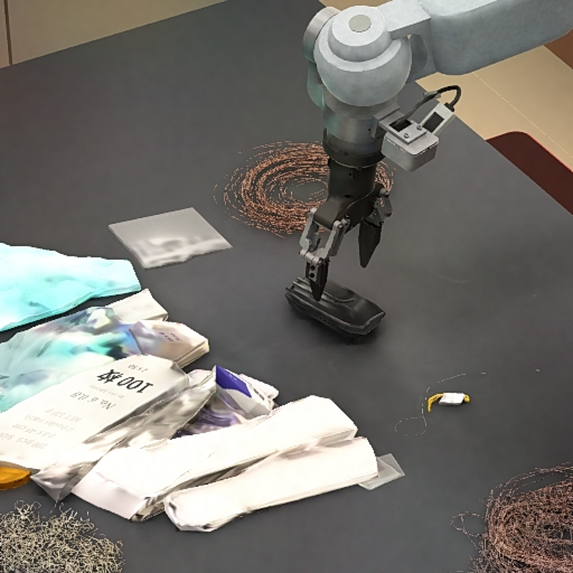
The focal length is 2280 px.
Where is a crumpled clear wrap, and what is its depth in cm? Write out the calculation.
Location: (139, 434)
Edges: (42, 487), (218, 389)
Size in the image = √((218 - 42)² + (487 - 389)²) = 201 px
Actual size ≈ 21.4 cm
Depth = focal length · actual size / size in the image = 2280 · 21.4 / 201 = 242.7 cm
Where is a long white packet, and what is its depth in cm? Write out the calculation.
Location: (186, 462)
Edges: (84, 500), (339, 407)
Size in the image = √((339 - 84)² + (500 - 407)²) = 271 px
Actual size ≈ 28.0 cm
Depth = focal length · actual size / size in the image = 2280 · 28.0 / 271 = 235.6 cm
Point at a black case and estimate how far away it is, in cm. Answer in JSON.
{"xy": [338, 300], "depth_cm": 248.2}
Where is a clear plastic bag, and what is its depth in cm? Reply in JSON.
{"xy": [180, 232], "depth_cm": 261.4}
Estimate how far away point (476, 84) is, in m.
4.276
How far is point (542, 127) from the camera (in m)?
4.162
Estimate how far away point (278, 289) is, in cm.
253.7
